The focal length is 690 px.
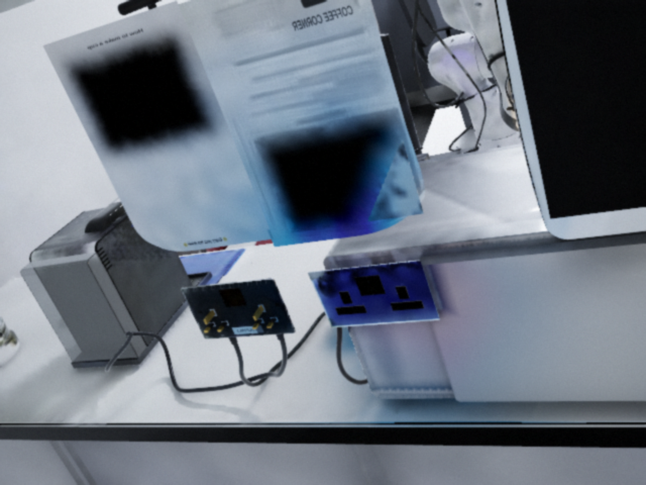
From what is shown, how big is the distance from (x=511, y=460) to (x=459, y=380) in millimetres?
145

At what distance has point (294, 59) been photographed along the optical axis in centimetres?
71.1

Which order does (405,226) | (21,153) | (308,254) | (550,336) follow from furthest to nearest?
(21,153)
(308,254)
(405,226)
(550,336)

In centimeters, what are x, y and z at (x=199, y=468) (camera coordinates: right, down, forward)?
(-20.7, 37.8, 116.4)

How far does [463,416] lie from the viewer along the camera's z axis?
909 millimetres

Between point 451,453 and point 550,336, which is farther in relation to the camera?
point 451,453

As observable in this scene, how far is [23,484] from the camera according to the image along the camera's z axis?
139.4 cm

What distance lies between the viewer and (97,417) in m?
1.193

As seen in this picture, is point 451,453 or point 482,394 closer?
point 482,394

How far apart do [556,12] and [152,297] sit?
0.967 metres

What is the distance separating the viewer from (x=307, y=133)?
29.56 inches

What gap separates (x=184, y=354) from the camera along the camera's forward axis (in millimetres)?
1286

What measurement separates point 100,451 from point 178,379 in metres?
0.195

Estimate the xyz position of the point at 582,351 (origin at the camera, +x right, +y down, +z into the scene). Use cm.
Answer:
(29.5, 12.3, 78.8)

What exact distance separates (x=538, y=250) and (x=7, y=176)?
1689 millimetres

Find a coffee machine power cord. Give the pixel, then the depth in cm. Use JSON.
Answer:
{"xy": [173, 380], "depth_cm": 120.3}

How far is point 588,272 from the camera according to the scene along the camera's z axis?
0.734 metres

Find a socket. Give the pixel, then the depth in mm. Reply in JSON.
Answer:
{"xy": [400, 300], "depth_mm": 829}

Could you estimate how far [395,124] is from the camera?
711 millimetres
